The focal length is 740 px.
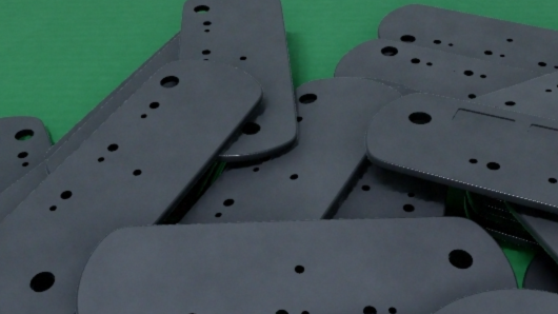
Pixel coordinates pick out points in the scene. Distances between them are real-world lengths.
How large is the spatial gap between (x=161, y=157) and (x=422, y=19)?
11.8 centimetres

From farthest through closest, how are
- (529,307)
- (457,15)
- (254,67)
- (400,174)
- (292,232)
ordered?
(457,15)
(254,67)
(400,174)
(292,232)
(529,307)

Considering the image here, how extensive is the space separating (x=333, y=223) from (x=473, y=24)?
12.0cm

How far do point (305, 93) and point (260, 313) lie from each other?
7.7 centimetres

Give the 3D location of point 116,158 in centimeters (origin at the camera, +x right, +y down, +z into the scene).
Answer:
(-3.8, 0.0, 17.3)

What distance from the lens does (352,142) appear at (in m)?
0.178

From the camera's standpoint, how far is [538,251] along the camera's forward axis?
0.564 feet

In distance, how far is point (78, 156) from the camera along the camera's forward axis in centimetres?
17.5

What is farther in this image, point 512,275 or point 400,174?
point 400,174

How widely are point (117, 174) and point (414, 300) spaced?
72 millimetres

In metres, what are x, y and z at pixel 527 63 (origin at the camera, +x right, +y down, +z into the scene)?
(0.076, -0.029, 0.226)

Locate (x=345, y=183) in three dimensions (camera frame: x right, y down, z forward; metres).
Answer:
(0.015, 0.006, 0.166)

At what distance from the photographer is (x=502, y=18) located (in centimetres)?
25.9

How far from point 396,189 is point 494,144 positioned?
0.95 inches

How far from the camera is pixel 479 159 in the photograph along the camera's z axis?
15.9cm

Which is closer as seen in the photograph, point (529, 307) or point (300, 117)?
point (529, 307)

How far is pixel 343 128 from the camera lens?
0.183m

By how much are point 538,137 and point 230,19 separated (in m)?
0.102

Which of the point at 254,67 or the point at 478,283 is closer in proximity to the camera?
the point at 478,283

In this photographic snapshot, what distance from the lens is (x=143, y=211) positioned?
16.1cm

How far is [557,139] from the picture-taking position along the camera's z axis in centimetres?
16.4

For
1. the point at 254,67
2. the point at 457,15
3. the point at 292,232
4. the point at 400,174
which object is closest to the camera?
the point at 292,232

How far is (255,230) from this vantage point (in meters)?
0.153
